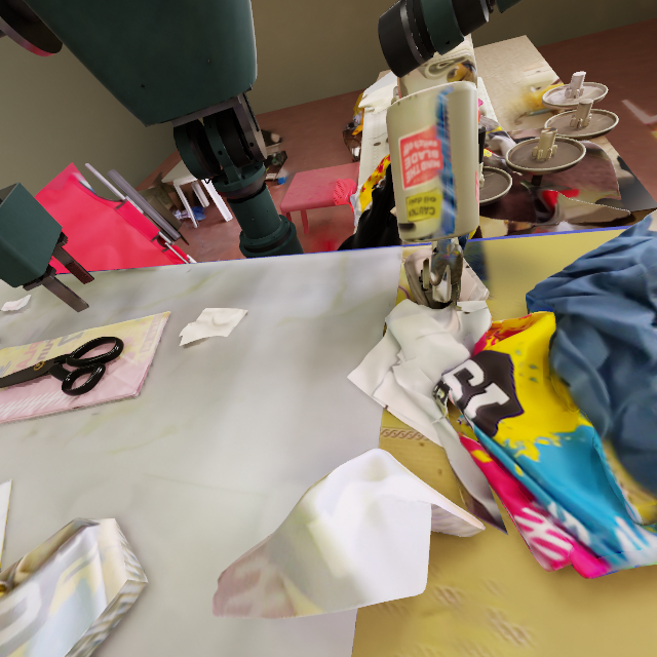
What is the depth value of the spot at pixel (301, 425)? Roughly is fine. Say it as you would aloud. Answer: Thirty-three centimetres
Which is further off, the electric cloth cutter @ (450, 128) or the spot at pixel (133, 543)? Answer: The spot at pixel (133, 543)
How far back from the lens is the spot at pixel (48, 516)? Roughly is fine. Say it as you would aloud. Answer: Thirty-four centimetres
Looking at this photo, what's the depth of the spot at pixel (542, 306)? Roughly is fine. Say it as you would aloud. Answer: Thirty-two centimetres
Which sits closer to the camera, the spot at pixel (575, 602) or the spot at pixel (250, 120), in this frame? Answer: The spot at pixel (575, 602)
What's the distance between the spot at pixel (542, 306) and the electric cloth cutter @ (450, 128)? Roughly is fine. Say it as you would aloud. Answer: Nineteen centimetres
